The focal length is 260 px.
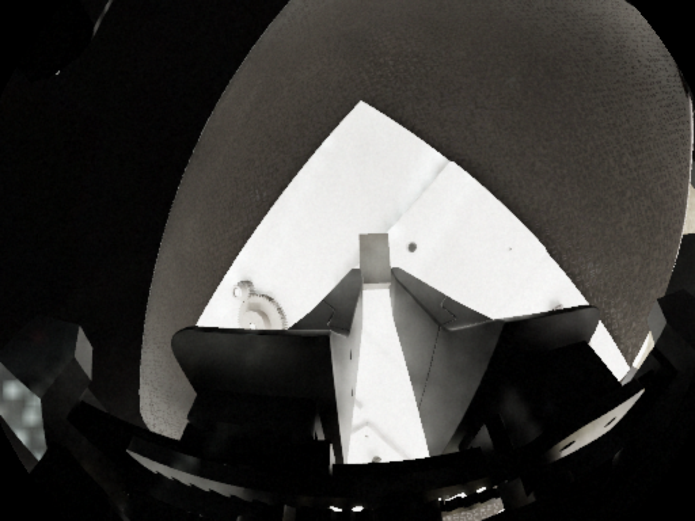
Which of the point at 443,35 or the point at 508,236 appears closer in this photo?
the point at 508,236

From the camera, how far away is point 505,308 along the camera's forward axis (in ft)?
0.61

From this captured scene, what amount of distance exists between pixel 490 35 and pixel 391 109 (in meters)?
0.15

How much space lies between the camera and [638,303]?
0.14 metres

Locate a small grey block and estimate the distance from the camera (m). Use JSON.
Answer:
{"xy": [375, 262], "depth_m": 0.105}

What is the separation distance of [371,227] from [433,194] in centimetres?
6.1

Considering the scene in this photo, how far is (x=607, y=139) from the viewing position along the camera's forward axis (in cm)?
14.8

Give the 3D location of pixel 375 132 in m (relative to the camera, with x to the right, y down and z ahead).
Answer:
(0.026, -0.119, 0.226)

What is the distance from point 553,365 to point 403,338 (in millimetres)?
56

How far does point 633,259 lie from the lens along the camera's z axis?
0.14 metres

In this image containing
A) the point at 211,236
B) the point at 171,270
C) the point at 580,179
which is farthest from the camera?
the point at 171,270

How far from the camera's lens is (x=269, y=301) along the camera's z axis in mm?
257

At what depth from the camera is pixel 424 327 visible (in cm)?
6.8

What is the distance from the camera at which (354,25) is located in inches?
9.36

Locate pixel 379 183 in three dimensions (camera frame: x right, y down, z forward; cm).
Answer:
(2.8, -6.8, 22.5)

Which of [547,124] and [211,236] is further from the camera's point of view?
[211,236]

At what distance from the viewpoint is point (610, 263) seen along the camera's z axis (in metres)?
0.15

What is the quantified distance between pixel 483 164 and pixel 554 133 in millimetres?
84
